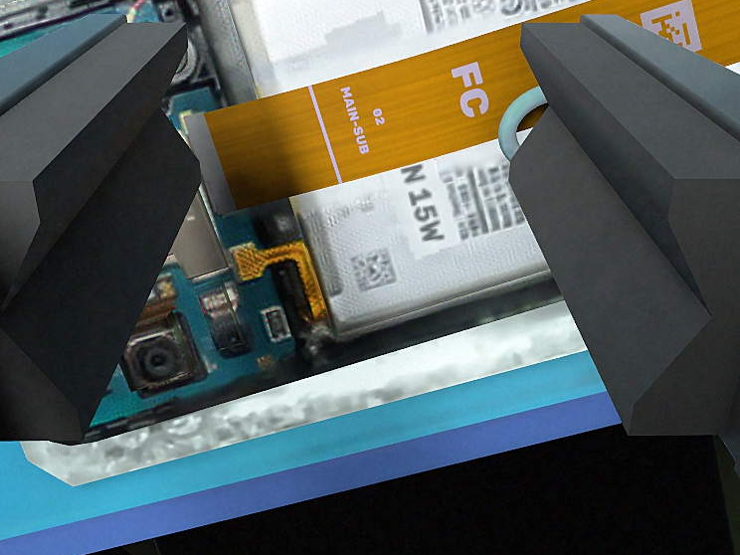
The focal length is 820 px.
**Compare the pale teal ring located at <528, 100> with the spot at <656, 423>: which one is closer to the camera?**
the spot at <656, 423>

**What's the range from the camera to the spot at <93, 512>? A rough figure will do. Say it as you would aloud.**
sixteen centimetres

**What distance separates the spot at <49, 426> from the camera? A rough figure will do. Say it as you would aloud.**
six centimetres

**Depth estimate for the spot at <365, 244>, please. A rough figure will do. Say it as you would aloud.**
fourteen centimetres

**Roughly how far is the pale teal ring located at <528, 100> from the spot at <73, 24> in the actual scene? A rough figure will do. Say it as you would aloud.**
seven centimetres

